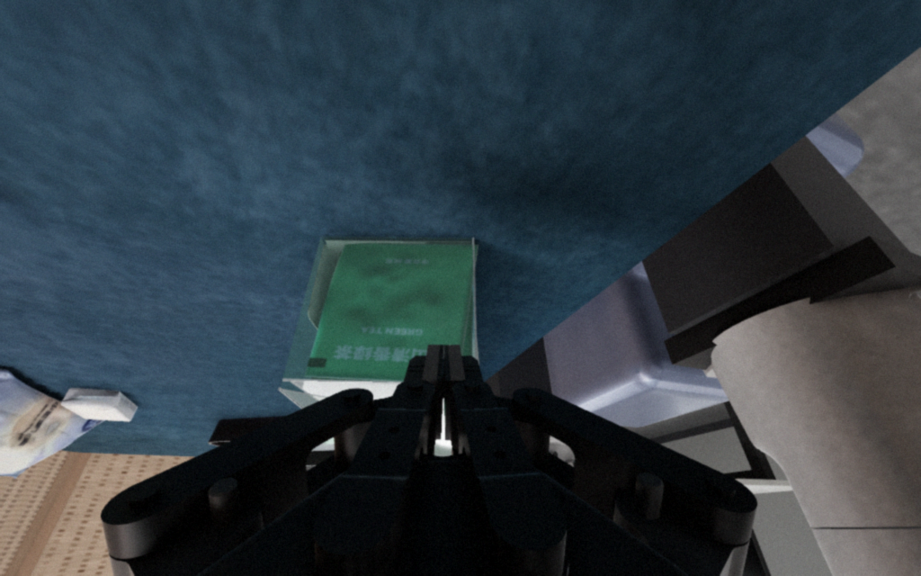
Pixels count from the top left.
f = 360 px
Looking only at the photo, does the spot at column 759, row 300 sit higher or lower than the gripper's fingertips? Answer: higher
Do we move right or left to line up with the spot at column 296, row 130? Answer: left
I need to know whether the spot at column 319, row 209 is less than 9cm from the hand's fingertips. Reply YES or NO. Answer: NO
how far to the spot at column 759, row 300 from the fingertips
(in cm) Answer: 28.8cm
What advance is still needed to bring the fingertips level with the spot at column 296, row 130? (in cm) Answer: 3.9cm
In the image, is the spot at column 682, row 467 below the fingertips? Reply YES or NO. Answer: YES
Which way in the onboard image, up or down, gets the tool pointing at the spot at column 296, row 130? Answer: up
